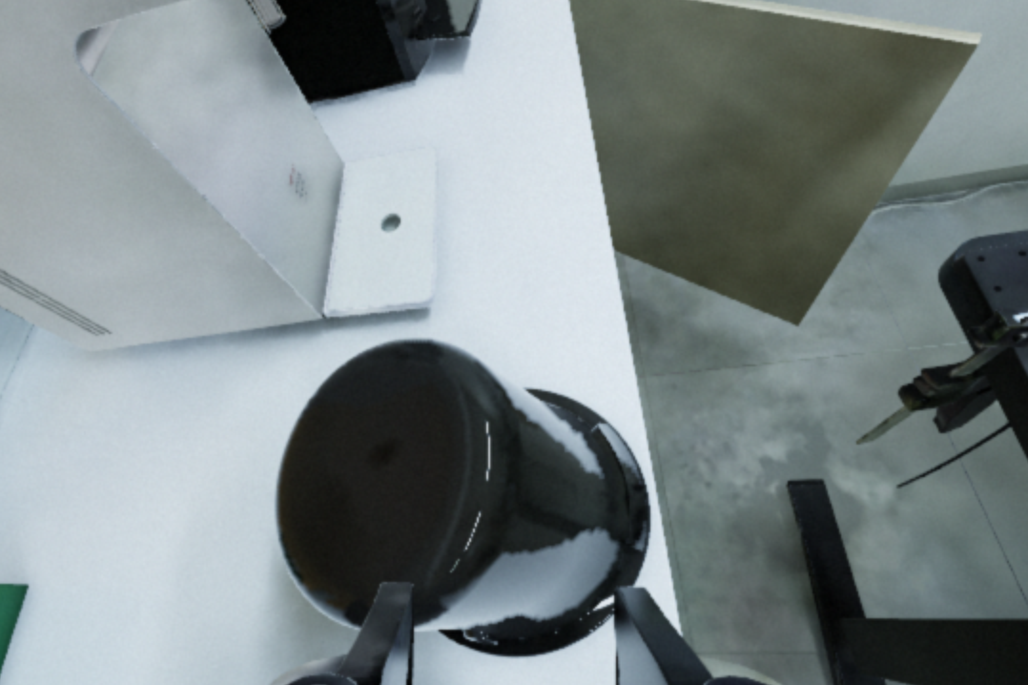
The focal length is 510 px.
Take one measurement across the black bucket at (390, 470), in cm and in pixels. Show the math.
Real span: about 21.5 cm
Edges: (280, 461), (650, 533)
Apparent span = sqrt((650 - 280)^2 + (533 - 461)^2) = 377 px
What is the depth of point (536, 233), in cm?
43.8
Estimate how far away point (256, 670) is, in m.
0.329
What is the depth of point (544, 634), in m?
0.296
